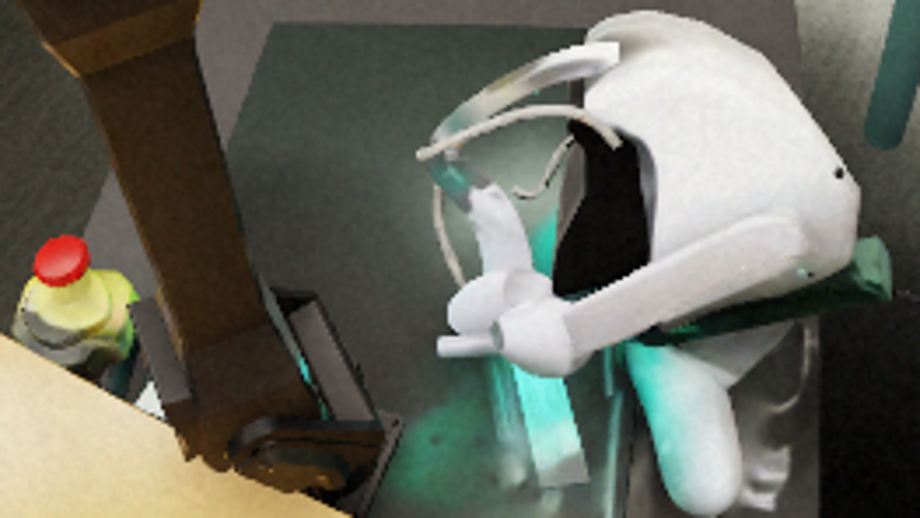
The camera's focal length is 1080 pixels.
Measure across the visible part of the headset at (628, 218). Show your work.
Real span: about 13.4 cm
Edges: (565, 49), (671, 331)
Apparent span = sqrt((671 - 565)^2 + (331 - 49)^2) = 301 px
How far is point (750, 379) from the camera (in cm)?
56.6
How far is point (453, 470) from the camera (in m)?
0.554
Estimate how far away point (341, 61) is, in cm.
75.5
